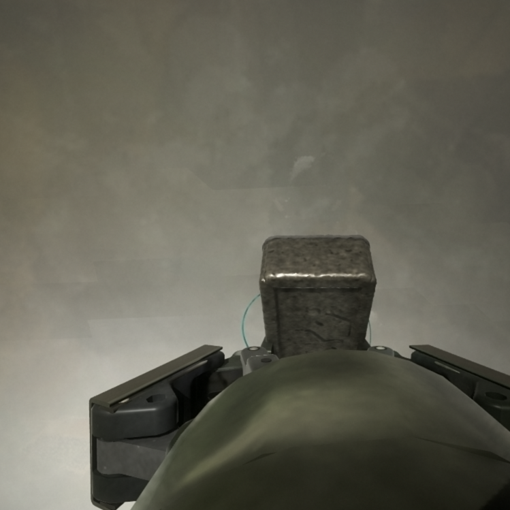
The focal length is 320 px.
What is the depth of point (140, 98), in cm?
32.4
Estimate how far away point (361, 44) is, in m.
0.310
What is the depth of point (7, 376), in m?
0.422
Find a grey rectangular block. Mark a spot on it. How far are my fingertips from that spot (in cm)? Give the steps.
Where the fingertips would meet: pixel (313, 349), depth ≈ 19.4 cm
Grey rectangular block: pixel (306, 302), depth ≈ 14.7 cm
Ahead = object depth - fingertip depth = 14.7 - 19.4 = -4.7 cm
Right of the fingertips ≈ -0.5 cm
Down from the fingertips ≈ -3.4 cm
Straight-line distance = sqrt(ahead^2 + right^2 + down^2) = sqrt((-4.7)^2 + (-0.5)^2 + (-3.4)^2) = 5.8 cm
